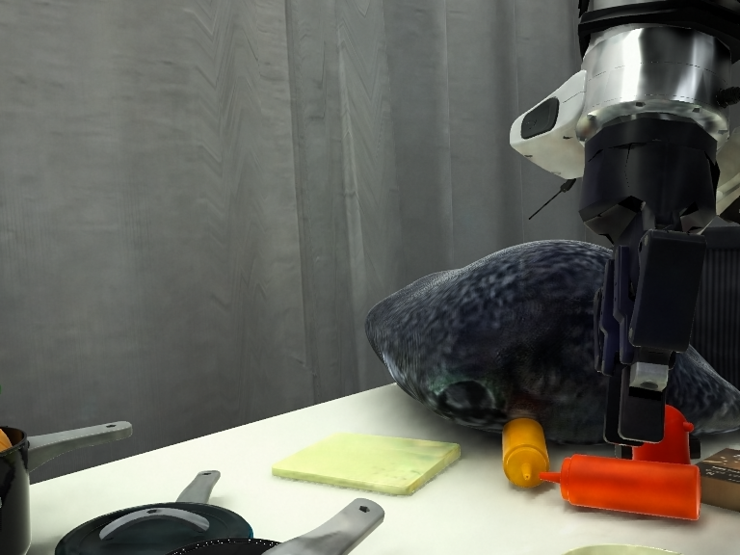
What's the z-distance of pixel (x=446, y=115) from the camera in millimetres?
1545 mm
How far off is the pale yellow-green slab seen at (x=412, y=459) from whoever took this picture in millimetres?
657 mm
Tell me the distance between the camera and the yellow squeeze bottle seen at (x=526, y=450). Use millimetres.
591 mm
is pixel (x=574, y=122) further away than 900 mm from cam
no
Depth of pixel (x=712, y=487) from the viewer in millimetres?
542 mm
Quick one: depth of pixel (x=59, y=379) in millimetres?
944 mm
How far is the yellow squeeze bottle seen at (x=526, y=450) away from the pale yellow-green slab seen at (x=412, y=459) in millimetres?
110 mm
